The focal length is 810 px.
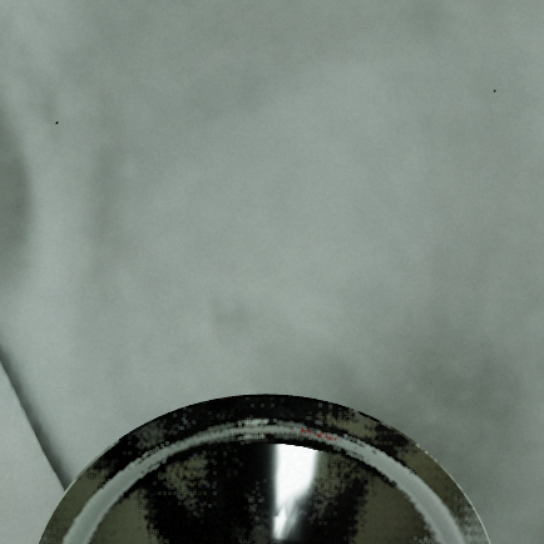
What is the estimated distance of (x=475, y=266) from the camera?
233mm

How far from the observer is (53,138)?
0.222 m

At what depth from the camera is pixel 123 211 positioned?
22.6 centimetres

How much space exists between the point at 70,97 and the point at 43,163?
0.78 inches

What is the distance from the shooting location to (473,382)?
9.42 inches

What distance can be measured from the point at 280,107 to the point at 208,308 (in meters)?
0.060

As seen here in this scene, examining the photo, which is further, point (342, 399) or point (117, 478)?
point (342, 399)

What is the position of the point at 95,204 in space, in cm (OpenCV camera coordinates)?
(-5.0, -1.9, 22.6)

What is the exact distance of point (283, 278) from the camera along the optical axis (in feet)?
0.760

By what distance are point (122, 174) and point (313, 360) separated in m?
0.077

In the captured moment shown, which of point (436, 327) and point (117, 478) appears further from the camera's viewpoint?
point (436, 327)

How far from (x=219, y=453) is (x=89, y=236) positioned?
3.65 inches

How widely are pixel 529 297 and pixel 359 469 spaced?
0.099m

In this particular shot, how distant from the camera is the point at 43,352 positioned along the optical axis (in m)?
0.233

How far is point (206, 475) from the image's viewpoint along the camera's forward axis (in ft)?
0.519

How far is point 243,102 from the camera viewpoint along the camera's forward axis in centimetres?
22.2

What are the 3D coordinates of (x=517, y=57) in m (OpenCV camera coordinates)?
(0.066, -0.058, 0.223)

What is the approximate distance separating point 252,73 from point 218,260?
0.052 m

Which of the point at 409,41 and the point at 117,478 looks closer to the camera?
the point at 117,478

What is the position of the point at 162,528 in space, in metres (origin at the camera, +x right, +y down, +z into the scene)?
(-0.022, 0.051, 0.159)

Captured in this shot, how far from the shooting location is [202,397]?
237 millimetres
